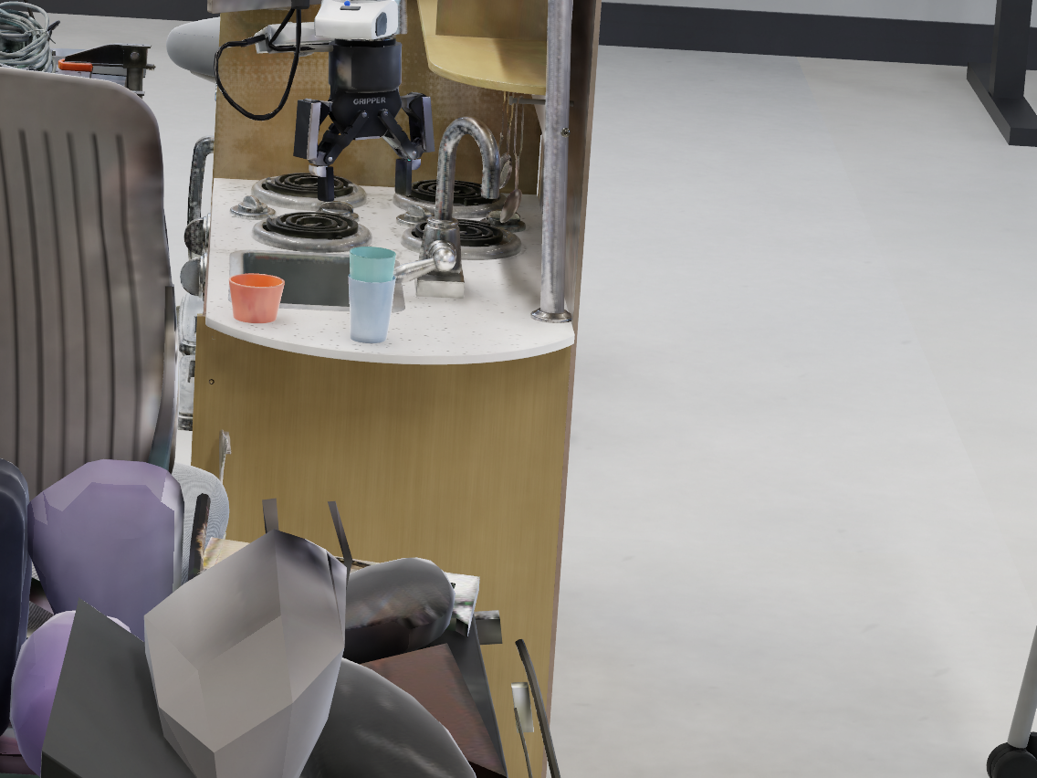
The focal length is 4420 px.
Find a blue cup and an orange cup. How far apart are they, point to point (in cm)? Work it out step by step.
Blue cup: pixel (369, 310), depth ≈ 450.9 cm
Orange cup: pixel (248, 303), depth ≈ 456.3 cm
Offset in the image plane ≈ 12.5 cm
Depth offset = 456.3 - 450.9 = 5.4 cm
Distance = √(offset in the image plane² + depth offset²) = √(12.5² + 5.4²) = 13.6 cm
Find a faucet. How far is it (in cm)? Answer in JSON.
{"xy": [449, 164], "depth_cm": 473.3}
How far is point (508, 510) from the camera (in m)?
4.687
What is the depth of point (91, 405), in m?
3.989
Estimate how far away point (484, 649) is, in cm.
472.1
